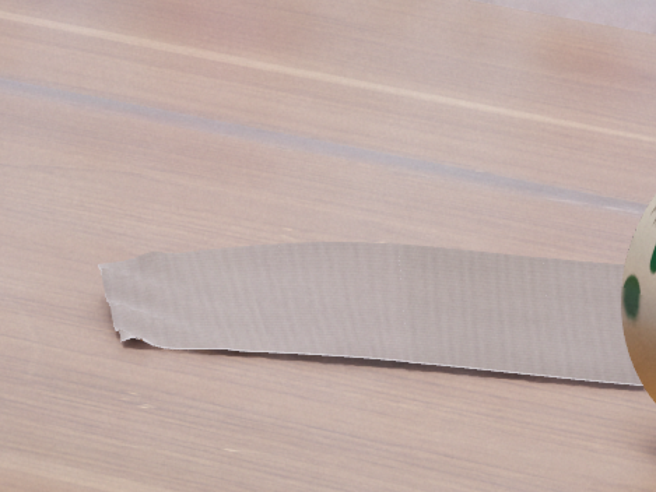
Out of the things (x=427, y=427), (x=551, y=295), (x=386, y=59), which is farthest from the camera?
(x=386, y=59)

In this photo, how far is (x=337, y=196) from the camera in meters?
1.32

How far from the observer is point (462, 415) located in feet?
3.62

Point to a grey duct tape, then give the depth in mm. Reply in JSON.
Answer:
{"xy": [251, 313], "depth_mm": 1150}

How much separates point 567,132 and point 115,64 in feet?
0.41

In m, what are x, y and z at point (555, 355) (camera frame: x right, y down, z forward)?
(0.048, 0.023, 1.148)

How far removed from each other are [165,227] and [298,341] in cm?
12.5

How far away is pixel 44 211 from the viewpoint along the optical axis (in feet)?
4.13

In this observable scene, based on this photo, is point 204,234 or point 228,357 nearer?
point 228,357

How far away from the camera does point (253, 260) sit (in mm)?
1171

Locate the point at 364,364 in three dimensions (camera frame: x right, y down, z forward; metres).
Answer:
(0.008, 0.025, 1.139)

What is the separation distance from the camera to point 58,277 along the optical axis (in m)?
1.19

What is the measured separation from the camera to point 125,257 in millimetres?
1218

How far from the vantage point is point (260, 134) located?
1388 mm

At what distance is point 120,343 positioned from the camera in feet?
3.72

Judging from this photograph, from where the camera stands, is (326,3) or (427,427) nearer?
(427,427)

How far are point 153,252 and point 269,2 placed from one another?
0.44m

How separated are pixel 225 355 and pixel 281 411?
47 millimetres
